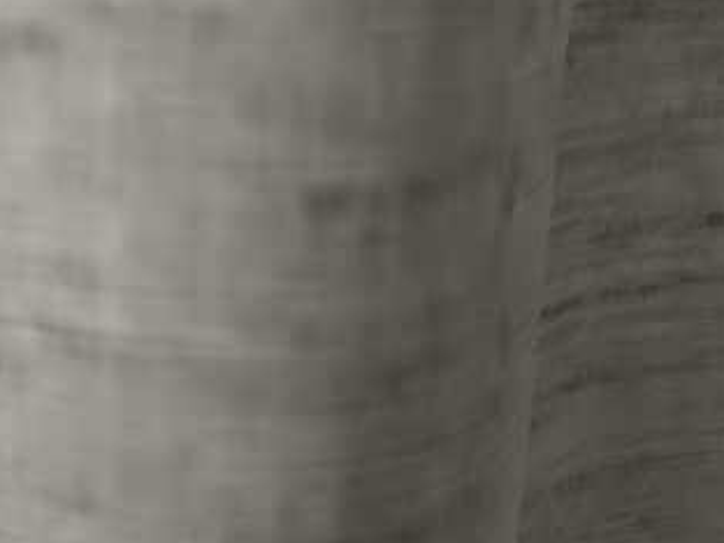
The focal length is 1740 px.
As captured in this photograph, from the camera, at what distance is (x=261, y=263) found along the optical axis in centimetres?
7.4

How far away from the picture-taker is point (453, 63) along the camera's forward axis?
75 millimetres

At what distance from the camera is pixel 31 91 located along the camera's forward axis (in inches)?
2.89

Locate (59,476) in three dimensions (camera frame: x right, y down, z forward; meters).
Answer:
(-0.014, 0.009, 0.077)

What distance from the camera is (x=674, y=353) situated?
0.218 m

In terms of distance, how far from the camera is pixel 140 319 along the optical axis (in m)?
0.074

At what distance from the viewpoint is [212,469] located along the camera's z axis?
0.076 meters

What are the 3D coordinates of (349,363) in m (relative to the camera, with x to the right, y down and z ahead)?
(-0.001, 0.004, 0.076)

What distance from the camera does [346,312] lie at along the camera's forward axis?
75 millimetres

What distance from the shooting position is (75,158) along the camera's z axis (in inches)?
2.89

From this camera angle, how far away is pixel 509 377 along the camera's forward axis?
85mm

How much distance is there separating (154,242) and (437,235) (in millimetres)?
13

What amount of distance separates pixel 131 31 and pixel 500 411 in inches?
1.06

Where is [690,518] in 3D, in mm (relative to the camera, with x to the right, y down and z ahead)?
(42, 32, 226)
